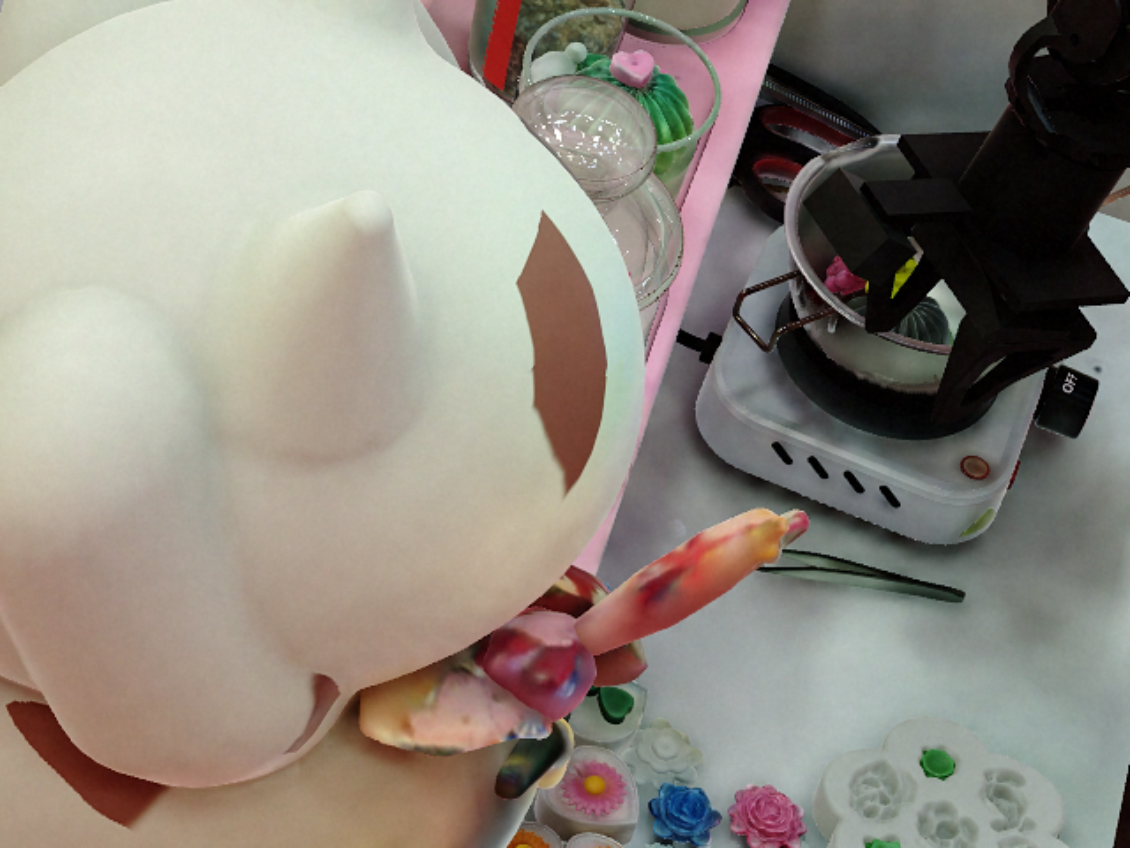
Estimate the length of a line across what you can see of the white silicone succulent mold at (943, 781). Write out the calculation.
Physical size ≈ 11.1 cm
Opposite edges: (819, 781), (1050, 781)
Size in pixels = 1050 − 819 = 231 px
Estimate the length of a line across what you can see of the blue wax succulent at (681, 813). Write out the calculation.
Physical size ≈ 3.4 cm
Opposite edges: (648, 805), (720, 823)
Size in pixels = √((720 − 648)² + (823 − 805)²) = 74 px
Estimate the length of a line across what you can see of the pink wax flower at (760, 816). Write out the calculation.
Physical size ≈ 3.4 cm
Opposite edges: (730, 816), (803, 816)
Size in pixels = 803 − 730 = 73 px
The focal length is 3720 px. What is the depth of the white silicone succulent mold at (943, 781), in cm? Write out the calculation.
Distance = focal length × physical size / size in pixels = 3720 × 11.1 / 231 = 178.8 cm
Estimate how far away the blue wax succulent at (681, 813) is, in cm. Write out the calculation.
Distance = focal length × physical size / size in pixels = 3720 × 3.4 / 74 = 170.9 cm
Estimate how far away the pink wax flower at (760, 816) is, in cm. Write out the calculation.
Distance = focal length × physical size / size in pixels = 3720 × 3.4 / 73 = 173.3 cm
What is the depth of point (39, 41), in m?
1.162
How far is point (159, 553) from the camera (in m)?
1.026
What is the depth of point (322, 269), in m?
0.998
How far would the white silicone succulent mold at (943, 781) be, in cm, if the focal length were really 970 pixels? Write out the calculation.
Distance = focal length × physical size / size in pixels = 970 × 11.1 / 231 = 46.6 cm
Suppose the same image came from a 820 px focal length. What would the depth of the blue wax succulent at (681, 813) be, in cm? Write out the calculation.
Distance = focal length × physical size / size in pixels = 820 × 3.4 / 74 = 37.7 cm
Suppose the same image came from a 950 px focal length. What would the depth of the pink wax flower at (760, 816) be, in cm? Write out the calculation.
Distance = focal length × physical size / size in pixels = 950 × 3.4 / 73 = 44.2 cm
